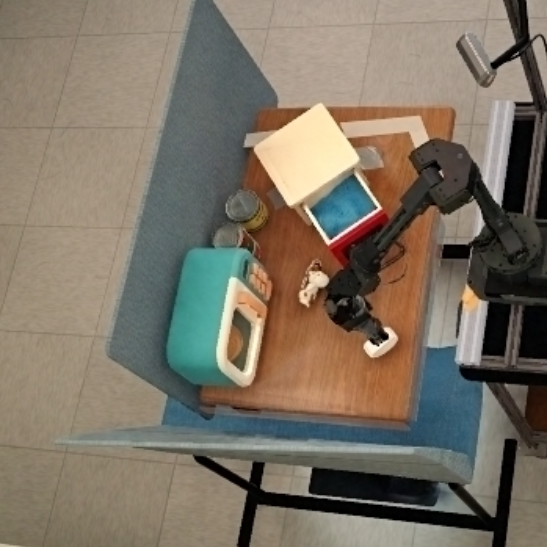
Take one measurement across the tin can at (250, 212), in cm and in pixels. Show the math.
Actual size ≈ 8.3 cm
Edge pixels: (232, 194), (264, 226)
Size in pixels = sqrt((264 - 232)^2 + (226 - 194)^2) = 45 px
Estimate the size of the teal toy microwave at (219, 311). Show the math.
Actual size ≈ 23.9 cm
Edge pixels: (205, 385), (232, 247)
Size in pixels = sqrt((232 - 205)^2 + (385 - 247)^2) = 141 px
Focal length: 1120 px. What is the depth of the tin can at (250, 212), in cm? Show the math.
Depth = focal length * actual size / size in pixels = 1120 * 8.3 / 45 = 206.6 cm
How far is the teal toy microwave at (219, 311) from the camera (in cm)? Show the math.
Depth = focal length * actual size / size in pixels = 1120 * 23.9 / 141 = 189.8 cm
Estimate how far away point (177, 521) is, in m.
2.62
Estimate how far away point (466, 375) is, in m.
1.87
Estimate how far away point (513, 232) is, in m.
1.72
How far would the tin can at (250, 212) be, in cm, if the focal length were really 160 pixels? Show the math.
Depth = focal length * actual size / size in pixels = 160 * 8.3 / 45 = 29.5 cm
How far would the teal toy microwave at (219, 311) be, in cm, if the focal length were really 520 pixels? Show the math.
Depth = focal length * actual size / size in pixels = 520 * 23.9 / 141 = 88.1 cm
